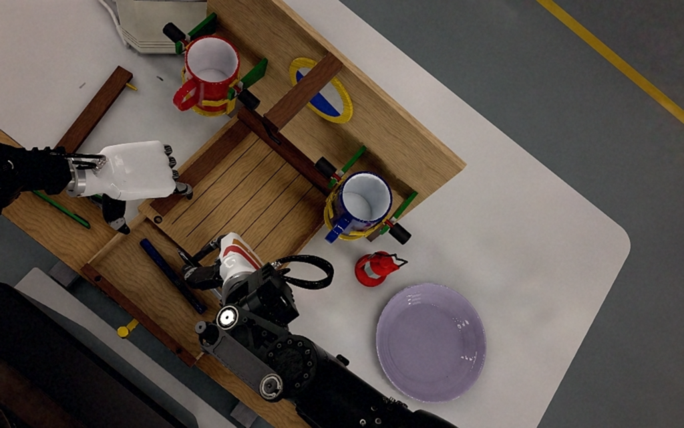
The blue mug at x=362, y=196 is at a depth of 88 cm.
The Euclidean distance from the rail at x=99, y=103 to the purple plate at x=430, y=351 measures 69 cm.
Measured point to point, the spot at pixel x=174, y=321 and the blue mug at x=362, y=196 are 35 cm apart.
The camera sees the rail at x=99, y=103 at a depth of 100 cm.
From the lens, the red mug at x=219, y=59 is about 85 cm away.
The camera depth at the blue pen at x=163, y=265 is 95 cm.
